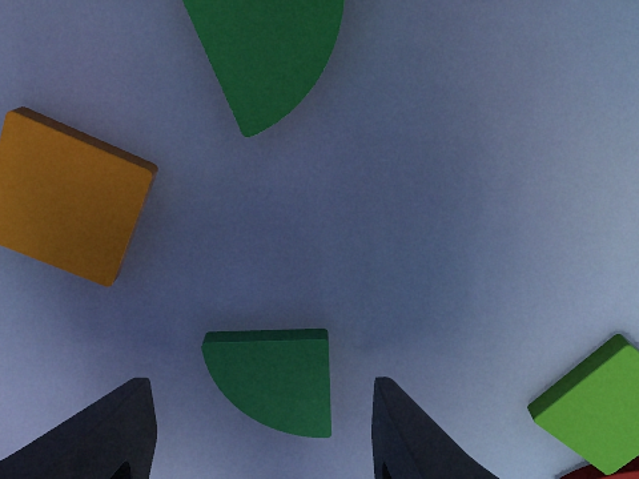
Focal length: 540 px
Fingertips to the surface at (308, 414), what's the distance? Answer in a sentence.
The distance separating the surface at (308, 414) from the fingertips is 0.7 in.

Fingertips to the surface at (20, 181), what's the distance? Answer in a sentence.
The distance separating the surface at (20, 181) from the fingertips is 2.4 in.

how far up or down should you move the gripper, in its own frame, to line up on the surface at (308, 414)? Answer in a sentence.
In gripper coordinates, the vertical correction needed to align with the surface at (308, 414) is 0.5 in down.

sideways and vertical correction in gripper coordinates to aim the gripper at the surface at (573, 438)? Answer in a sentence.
The sideways and vertical offset from the gripper's axis to the surface at (573, 438) is 2.6 in right and 0.7 in down.

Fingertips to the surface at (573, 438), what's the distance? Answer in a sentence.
The distance separating the surface at (573, 438) from the fingertips is 2.8 in.

